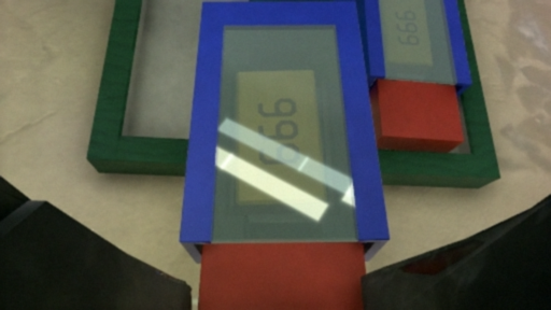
Relative to the gripper's current aim, how far over and up or down is the sleeve @ (x=298, y=163)?
Right: 0.4cm and up: 1.9cm.
How far in front of the tool tip does the sleeve @ (x=298, y=163) sit along the tool axis, ignoring sideways offset?
1.5cm.
